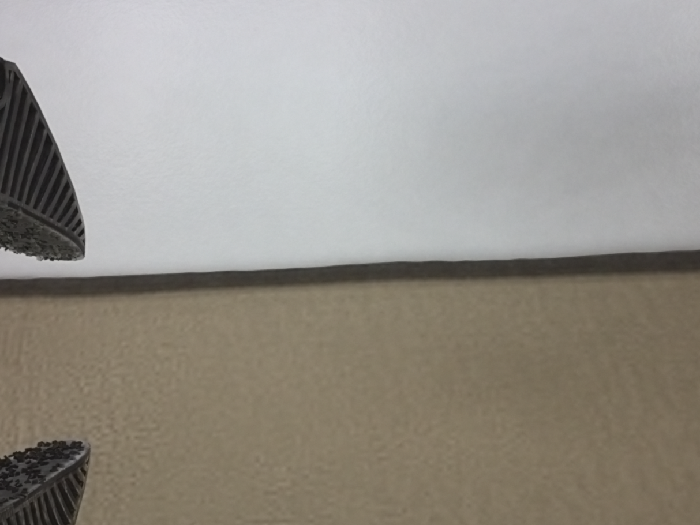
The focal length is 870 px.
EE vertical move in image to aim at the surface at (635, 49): Up
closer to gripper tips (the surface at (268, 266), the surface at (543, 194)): The surface at (268, 266)
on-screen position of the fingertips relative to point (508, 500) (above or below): Above
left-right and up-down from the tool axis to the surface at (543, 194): 119 mm to the right, 55 mm up
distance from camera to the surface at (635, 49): 351 mm
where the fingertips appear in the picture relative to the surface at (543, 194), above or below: Below
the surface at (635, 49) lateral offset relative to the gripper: 157 mm to the right
